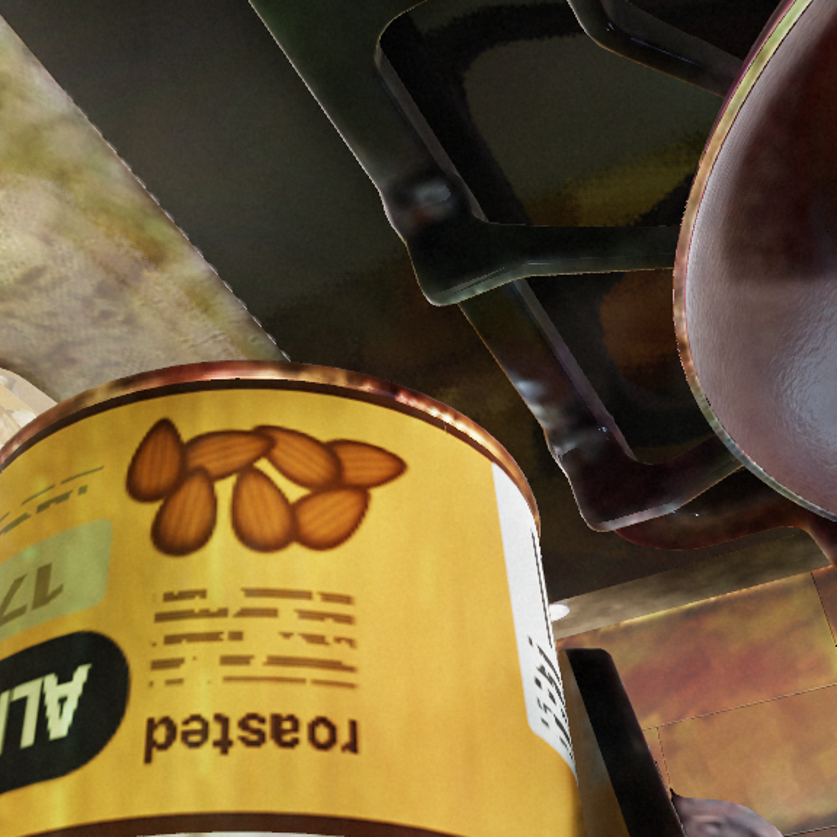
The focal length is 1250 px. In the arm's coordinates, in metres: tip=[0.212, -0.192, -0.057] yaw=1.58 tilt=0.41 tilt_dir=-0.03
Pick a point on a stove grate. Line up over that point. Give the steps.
Stove grate: at (342, 42)
Where the gripper would land: (258, 584)
Gap right in the picture: about 0.014 m
Gap up in the picture: about 0.012 m
Picture right, in the arm's axes = (cos(yaw), sin(yaw)) = (cos(1.58), sin(1.58)) = (-0.009, 1.000)
Picture up, in the arm's axes = (-sin(yaw), cos(yaw)) = (-1.000, -0.009)
Move = gap right * picture right + gap up * picture up = 0.014 * (-0.009, 1.000) + 0.012 * (-1.000, -0.009) = (-0.012, 0.014) m
Goal = tip + move = (0.212, -0.192) + (-0.012, 0.014) = (0.200, -0.178) m
Length of the move = sqrt((-0.012)^2 + 0.014^2) = 0.018 m
Lined up already (within 0.02 m)? 0.018 < 0.02, so yes
